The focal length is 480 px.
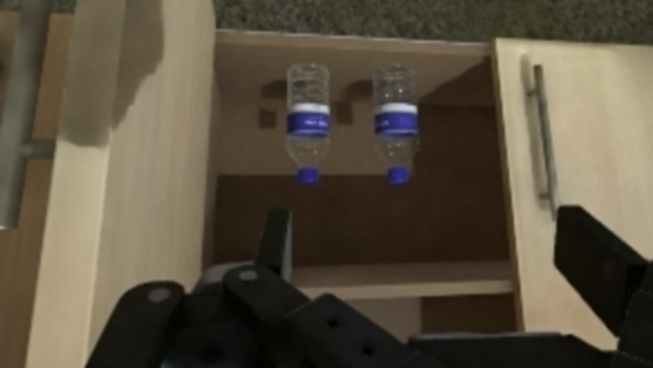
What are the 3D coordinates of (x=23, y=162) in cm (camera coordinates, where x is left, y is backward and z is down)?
(12.9, -21.0, -1.2)

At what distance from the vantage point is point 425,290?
643mm

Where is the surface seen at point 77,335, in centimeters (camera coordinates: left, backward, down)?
(8.4, -17.7, 4.8)

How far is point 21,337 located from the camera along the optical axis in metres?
0.553

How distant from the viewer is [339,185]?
0.942 metres

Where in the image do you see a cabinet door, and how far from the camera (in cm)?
(126, 178), 21.2 cm

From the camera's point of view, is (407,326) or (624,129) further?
(407,326)

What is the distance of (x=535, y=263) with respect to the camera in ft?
2.117

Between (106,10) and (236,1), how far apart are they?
805 mm

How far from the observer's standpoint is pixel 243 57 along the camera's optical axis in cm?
68.4

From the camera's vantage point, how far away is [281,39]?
63.7 cm

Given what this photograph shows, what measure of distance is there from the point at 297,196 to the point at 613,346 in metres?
0.539

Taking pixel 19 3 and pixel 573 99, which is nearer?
pixel 573 99

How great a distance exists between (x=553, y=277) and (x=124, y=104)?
1.992 ft

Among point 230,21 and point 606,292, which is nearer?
point 606,292

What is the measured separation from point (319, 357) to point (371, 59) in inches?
25.70

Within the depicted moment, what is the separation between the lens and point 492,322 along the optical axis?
0.968 metres

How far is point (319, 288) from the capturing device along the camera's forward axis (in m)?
0.623
